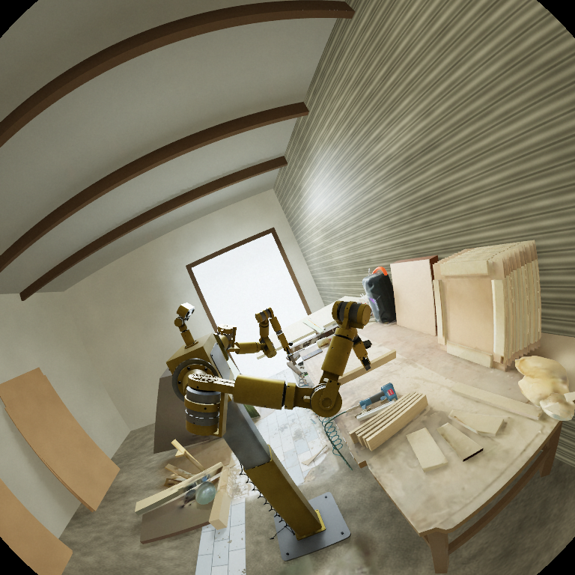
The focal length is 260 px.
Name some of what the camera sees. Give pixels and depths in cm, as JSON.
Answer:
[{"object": "square panel", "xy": [409, 287], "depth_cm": 157.5}, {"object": "long beige strip", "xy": [481, 394], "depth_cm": 71.7}, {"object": "beige wooden strip", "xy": [375, 364], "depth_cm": 103.3}]

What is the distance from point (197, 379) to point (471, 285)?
1.09m

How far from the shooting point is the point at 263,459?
106.6 centimetres

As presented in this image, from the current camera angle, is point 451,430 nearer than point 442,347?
Yes

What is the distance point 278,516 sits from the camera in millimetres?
1330

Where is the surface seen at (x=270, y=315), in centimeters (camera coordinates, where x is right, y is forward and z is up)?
(-10.4, 161.8, -17.4)

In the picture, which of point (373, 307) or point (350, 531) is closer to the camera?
point (350, 531)

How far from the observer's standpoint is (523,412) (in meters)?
0.52

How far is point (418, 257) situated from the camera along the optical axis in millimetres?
1527

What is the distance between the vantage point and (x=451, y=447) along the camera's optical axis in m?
0.59

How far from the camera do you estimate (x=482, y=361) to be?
87.3cm

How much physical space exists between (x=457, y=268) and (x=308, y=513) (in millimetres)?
1510

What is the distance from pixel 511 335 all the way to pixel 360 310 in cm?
68.3

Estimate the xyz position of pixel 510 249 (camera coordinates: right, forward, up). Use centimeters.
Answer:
(88.2, 76.9, 15.0)

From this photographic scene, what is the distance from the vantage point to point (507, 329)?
29.69 inches

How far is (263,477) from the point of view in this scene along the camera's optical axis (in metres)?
1.06

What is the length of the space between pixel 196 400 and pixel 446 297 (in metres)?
1.15

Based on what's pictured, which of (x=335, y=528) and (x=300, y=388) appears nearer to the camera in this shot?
(x=300, y=388)
